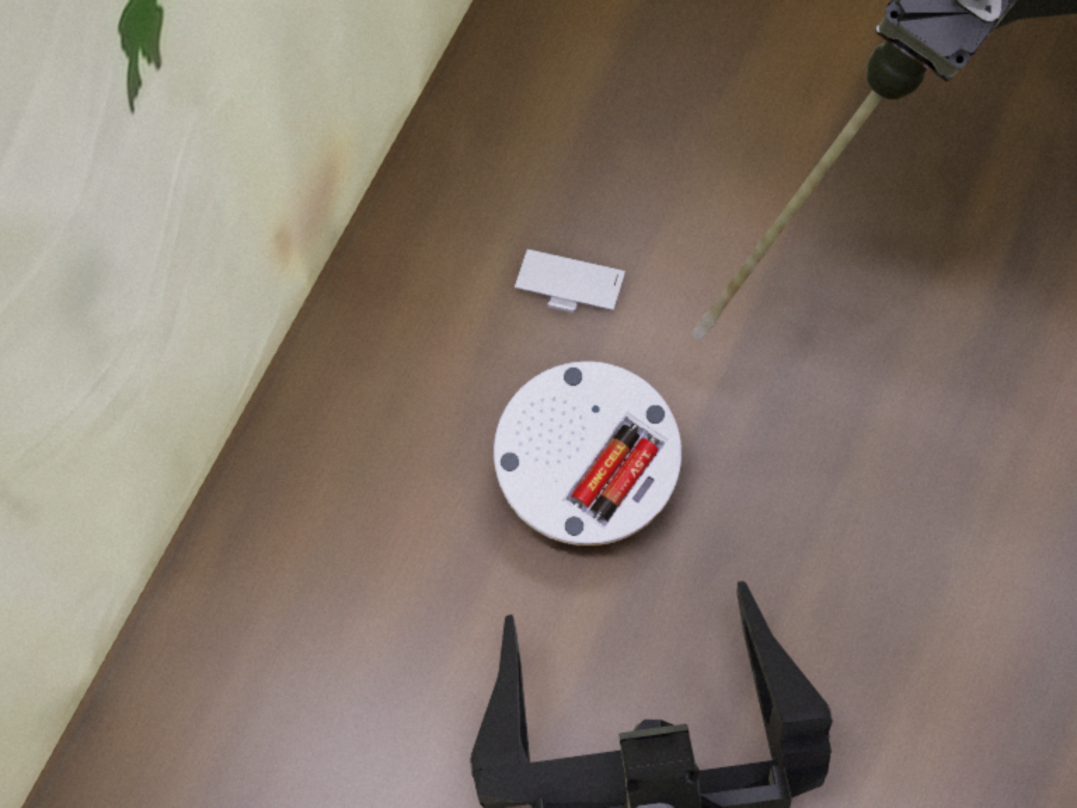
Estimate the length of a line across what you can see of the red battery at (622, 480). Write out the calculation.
Physical size: about 4.4 cm
Edges: (596, 517), (651, 442)
Size in pixels = sqrt((651 - 596)^2 + (517 - 442)^2) = 93 px
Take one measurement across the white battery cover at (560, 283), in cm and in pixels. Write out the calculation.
Physical size: about 5.3 cm
Edges: (518, 274), (616, 296)
Size in pixels = sqrt((616 - 518)^2 + (296 - 274)^2) = 100 px
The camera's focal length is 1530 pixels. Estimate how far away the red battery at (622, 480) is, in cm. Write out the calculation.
Distance from the camera = focal length * physical size / size in pixels = 1530 * 4.4 / 93 = 72.4 cm
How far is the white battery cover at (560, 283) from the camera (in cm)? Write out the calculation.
Distance from the camera = focal length * physical size / size in pixels = 1530 * 5.3 / 100 = 81.1 cm
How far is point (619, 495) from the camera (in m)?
0.724
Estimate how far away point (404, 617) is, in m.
0.756
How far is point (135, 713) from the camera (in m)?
0.755
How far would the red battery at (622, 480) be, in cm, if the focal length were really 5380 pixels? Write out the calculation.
Distance from the camera = focal length * physical size / size in pixels = 5380 * 4.4 / 93 = 254.5 cm
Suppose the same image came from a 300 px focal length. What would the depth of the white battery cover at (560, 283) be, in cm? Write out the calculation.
Distance from the camera = focal length * physical size / size in pixels = 300 * 5.3 / 100 = 15.9 cm
